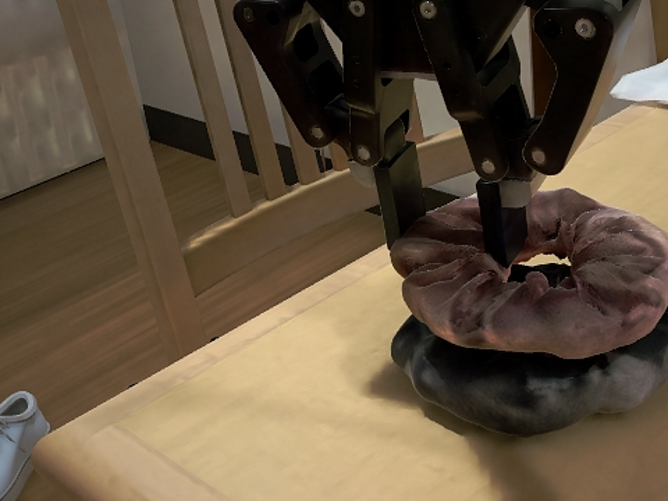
est. distance the chair at [107, 102] to the mauve scrunchie at [599, 306]: 66.1 centimetres
more distant: the chair at [107, 102] or the point at [49, 390]: the point at [49, 390]
the point at [522, 20] vs the mauve scrunchie at [599, 306] closest: the mauve scrunchie at [599, 306]
camera-to-point at [441, 280] distance: 35.0 centimetres
the point at [25, 459] to the point at [522, 20] dist: 109.5 centimetres
the point at [510, 121] depth: 35.5 centimetres
larger camera distance the point at [25, 459] or the point at [608, 265]: the point at [25, 459]
estimated depth of the point at [139, 366]: 187.3 centimetres
